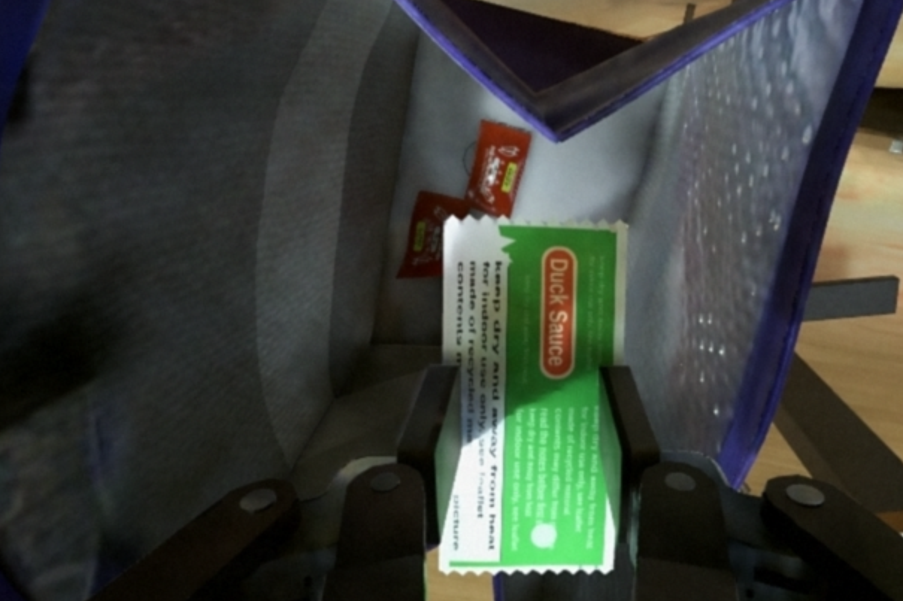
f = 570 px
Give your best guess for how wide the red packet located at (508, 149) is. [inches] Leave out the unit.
1.7
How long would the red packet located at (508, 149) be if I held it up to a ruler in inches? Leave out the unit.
3.1
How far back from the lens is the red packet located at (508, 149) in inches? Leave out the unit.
19.3
